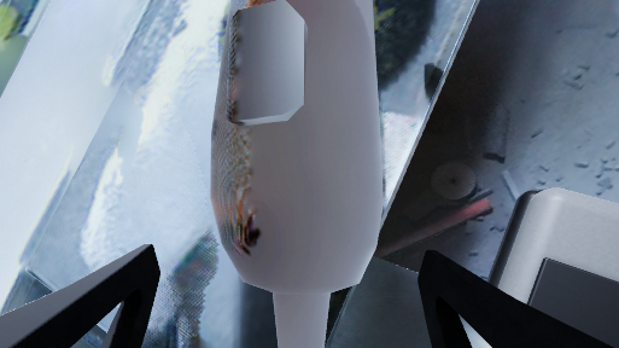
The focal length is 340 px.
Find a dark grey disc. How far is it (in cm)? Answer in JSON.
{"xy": [457, 192], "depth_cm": 84.0}
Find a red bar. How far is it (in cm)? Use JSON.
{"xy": [413, 239], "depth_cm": 84.7}
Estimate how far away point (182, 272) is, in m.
0.190
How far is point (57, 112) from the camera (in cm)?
25.3
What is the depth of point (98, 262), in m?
0.211
